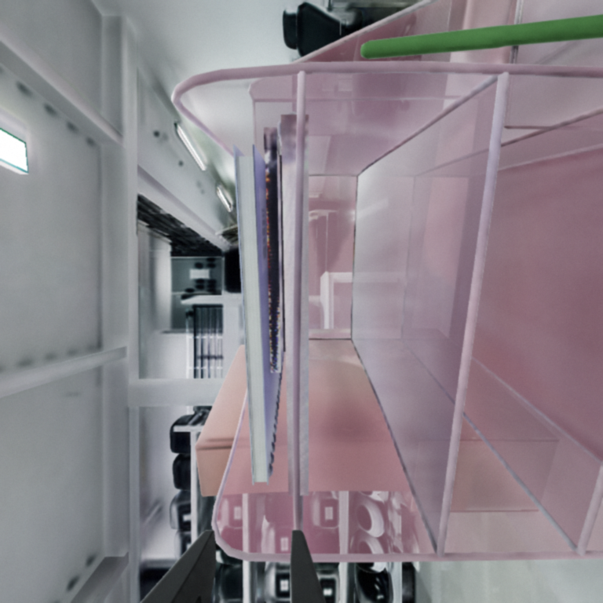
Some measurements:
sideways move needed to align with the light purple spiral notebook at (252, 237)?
left 8 millimetres
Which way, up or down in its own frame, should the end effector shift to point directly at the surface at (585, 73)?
up
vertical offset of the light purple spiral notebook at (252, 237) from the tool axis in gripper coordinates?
up 95 millimetres
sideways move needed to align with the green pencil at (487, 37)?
right 118 millimetres
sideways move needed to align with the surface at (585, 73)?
right 117 millimetres
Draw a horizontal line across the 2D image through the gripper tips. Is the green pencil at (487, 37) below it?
no
